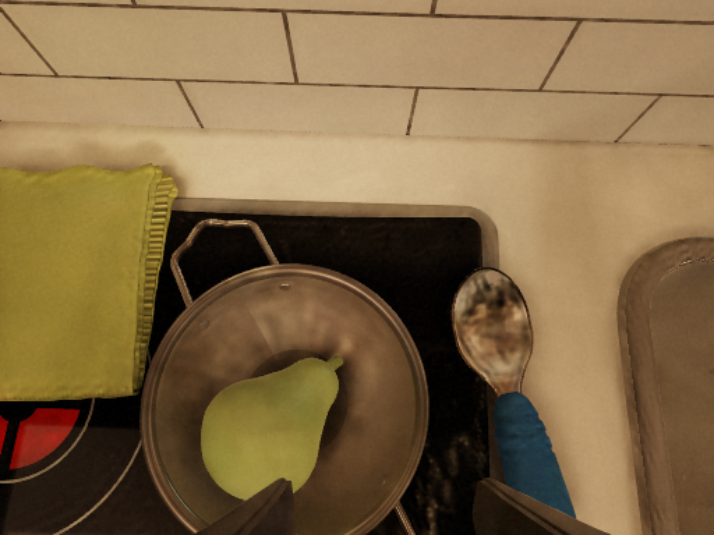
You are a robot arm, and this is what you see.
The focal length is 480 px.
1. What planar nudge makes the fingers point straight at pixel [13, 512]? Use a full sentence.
You point straight at pixel [13, 512] after moving 13.2 cm left and 7.4 cm down.
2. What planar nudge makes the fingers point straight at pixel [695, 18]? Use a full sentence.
You point straight at pixel [695, 18] after moving 10.3 cm right and 8.7 cm up.
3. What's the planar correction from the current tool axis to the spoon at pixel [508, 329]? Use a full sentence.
It's 5.6 cm right and 2.5 cm down in the gripper's frame.
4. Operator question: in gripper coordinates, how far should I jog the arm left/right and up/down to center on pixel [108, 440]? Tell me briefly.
Shift 10.1 cm left and 5.6 cm down.
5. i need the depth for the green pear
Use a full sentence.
The z-distance from the camera to the green pear is 14.6 cm.
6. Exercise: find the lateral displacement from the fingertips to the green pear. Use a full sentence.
The lateral offset of the green pear from the gripper fingertips is 3.1 cm left.
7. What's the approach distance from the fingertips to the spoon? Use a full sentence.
The gripper's remaining advance to be level with the spoon is 9.3 cm.
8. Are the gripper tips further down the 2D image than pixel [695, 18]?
Yes.
